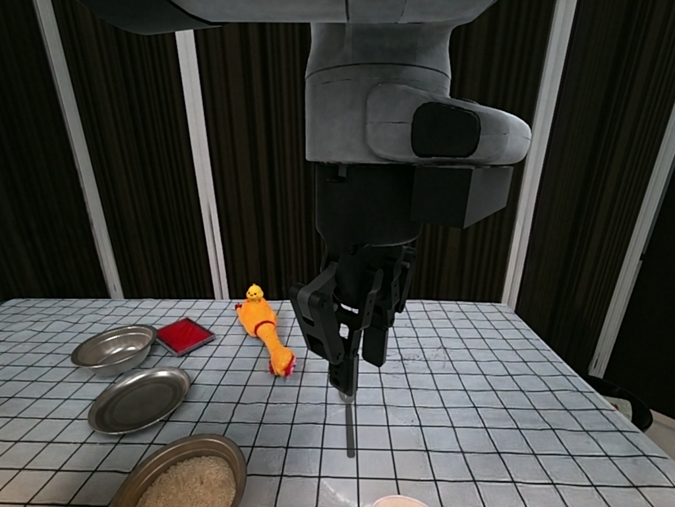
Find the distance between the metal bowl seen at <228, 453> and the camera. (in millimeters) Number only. 359
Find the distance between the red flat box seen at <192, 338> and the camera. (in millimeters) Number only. 625
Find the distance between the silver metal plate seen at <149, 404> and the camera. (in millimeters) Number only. 476
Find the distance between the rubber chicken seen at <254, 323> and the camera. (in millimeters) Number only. 625
